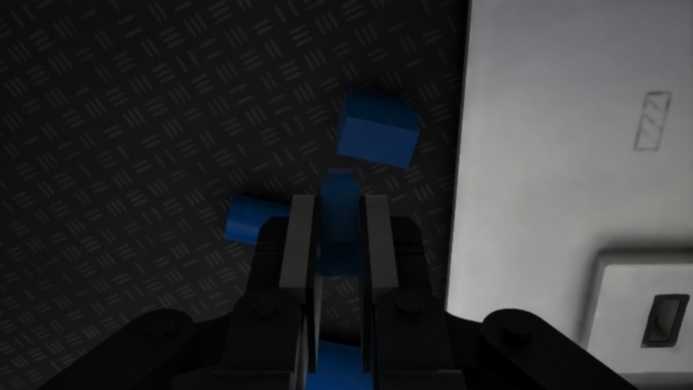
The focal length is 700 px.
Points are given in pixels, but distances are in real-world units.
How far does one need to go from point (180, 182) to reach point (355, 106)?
7.2 centimetres

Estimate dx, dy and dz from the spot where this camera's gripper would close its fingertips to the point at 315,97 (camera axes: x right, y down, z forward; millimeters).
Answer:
(-8, -42, 56)

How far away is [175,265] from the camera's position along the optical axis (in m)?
0.251

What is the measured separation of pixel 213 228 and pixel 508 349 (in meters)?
0.148

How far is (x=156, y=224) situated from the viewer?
0.795 feet

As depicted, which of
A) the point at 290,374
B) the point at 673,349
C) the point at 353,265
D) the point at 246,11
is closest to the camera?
the point at 290,374

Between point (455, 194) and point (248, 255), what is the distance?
76 millimetres

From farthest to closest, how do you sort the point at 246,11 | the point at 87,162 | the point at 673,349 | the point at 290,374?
the point at 673,349 → the point at 87,162 → the point at 246,11 → the point at 290,374

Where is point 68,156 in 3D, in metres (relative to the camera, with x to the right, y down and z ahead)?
(-0.091, -0.013, 0.229)

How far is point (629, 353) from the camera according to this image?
0.832 feet

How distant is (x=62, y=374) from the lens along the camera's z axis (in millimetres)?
111

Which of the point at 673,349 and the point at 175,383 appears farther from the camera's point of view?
the point at 673,349

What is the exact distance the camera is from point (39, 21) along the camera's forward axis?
20.6 cm

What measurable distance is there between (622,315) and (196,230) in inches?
5.99

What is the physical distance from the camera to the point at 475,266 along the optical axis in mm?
244

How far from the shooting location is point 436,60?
212 millimetres

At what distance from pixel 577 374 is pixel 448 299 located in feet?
0.463

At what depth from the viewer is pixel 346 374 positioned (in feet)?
0.808

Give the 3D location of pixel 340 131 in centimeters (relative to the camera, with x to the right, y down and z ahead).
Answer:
(-0.2, -1.8, 19.9)

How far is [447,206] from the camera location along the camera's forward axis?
23.9cm

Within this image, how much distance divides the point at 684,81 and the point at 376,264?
12.9 cm

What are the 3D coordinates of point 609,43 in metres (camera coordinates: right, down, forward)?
(0.077, -0.044, 0.203)

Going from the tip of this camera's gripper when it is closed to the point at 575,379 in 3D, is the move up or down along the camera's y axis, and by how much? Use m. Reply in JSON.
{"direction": "down", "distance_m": 0.017}

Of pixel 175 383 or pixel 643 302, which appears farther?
pixel 643 302

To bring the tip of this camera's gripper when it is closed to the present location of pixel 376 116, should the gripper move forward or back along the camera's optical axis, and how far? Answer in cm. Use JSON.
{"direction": "forward", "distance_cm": 3.3}

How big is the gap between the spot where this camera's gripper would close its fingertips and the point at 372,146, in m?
0.043

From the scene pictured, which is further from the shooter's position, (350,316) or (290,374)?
(350,316)
